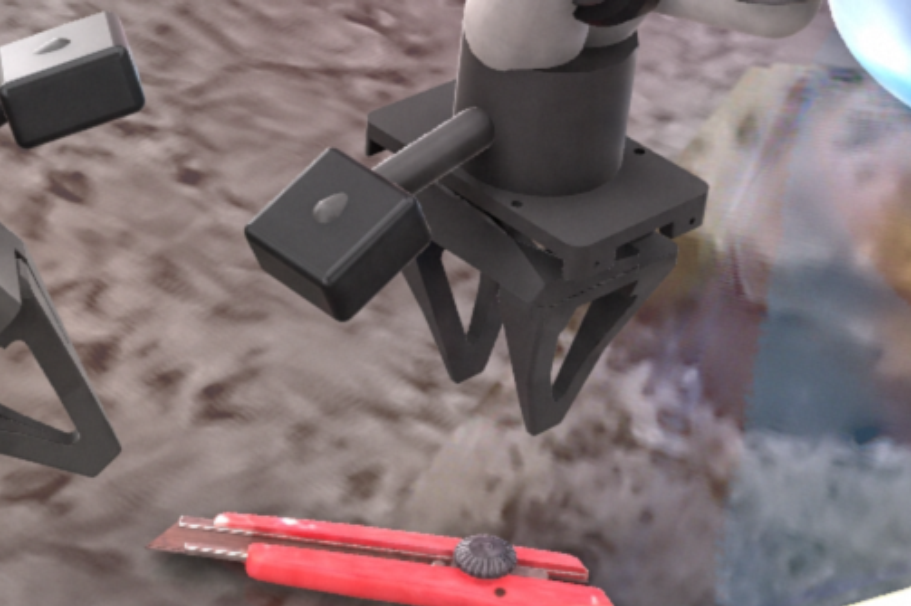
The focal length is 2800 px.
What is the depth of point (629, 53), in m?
0.885
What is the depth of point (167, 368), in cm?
109.5
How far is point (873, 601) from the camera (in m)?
1.005
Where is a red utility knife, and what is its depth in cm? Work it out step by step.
Pixel: (350, 559)
Opposite edges: (175, 523), (606, 597)
Size in pixels = √((606 - 175)² + (597 - 523)²) = 437 px
True size ≈ 15.5 cm
Distance from the camera = focal length × true size / size in pixels = 2800 × 15.5 / 437 = 99.3 cm
